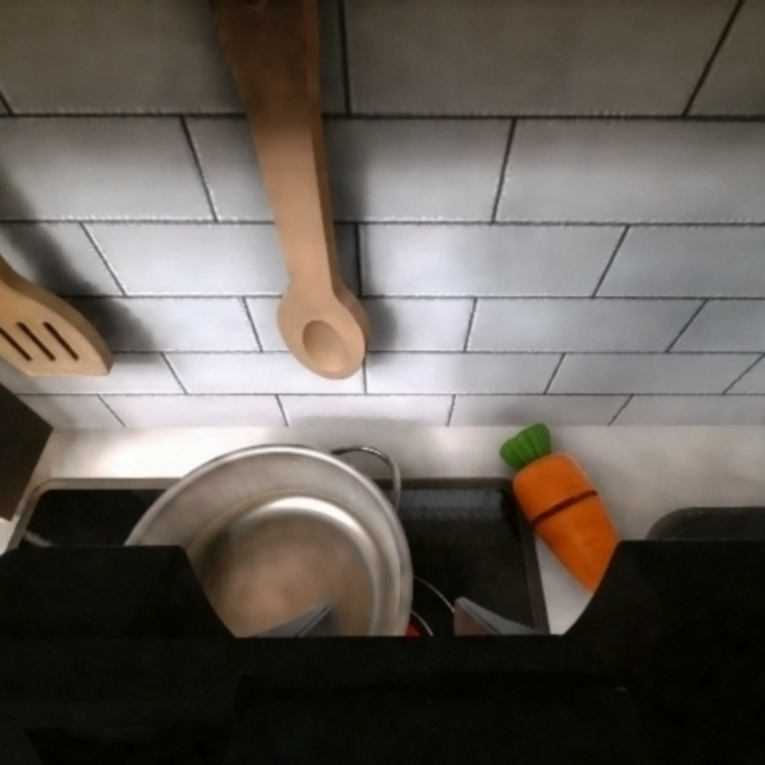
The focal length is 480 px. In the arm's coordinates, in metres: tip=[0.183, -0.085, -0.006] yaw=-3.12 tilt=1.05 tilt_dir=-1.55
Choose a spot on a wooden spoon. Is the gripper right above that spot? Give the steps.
Wooden spoon: pixel (340, 327)
Going straight down, the gripper lands at: (395, 627)
Error right in the picture ≈ -0.020 m
Error up in the picture ≈ 0.092 m
Picture right, in the arm's axes = (cos(yaw), sin(yaw)) = (cos(-3.12), sin(-3.12)) = (-1.000, -0.022)
Picture up, in the arm's axes = (-sin(yaw), cos(yaw)) = (0.022, -1.000)
Move = error right × picture right + error up × picture up = -0.020 × (-1.000, -0.022) + 0.092 × (0.022, -1.000) = (0.022, -0.092) m
Goal = tip + move = (0.183, -0.085) + (0.022, -0.092) = (0.205, -0.177) m
Length of the move = √(0.022² + (-0.092)²) = 0.095 m
Lined up (within 0.02 m)? 0.095 ≥ 0.02, so no
